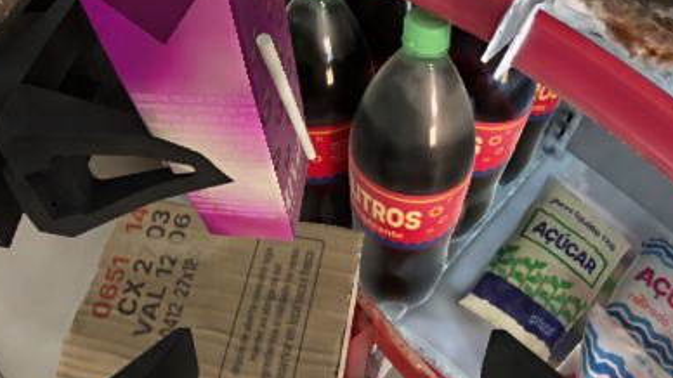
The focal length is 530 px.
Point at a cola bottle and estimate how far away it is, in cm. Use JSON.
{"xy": [401, 155], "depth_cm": 35.2}
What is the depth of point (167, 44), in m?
0.12
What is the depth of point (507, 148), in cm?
46.0
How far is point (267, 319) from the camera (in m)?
0.29
